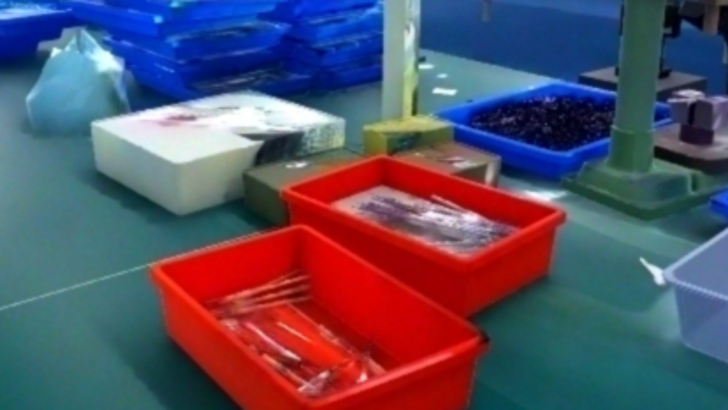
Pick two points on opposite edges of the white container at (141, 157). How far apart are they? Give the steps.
Physical span ≈ 27.6 cm
Edges: (105, 175), (344, 125)
Apparent span = √((344 − 105)² + (175 − 125)²) = 244 px
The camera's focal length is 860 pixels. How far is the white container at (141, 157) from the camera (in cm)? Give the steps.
Distance = focal length × physical span ÷ apparent span = 860 × 27.6 ÷ 244 = 97.3 cm
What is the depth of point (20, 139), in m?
1.135
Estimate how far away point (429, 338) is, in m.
0.582
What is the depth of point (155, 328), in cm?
66.5
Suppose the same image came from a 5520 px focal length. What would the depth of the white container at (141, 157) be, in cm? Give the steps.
Distance = focal length × physical span ÷ apparent span = 5520 × 27.6 ÷ 244 = 624.4 cm
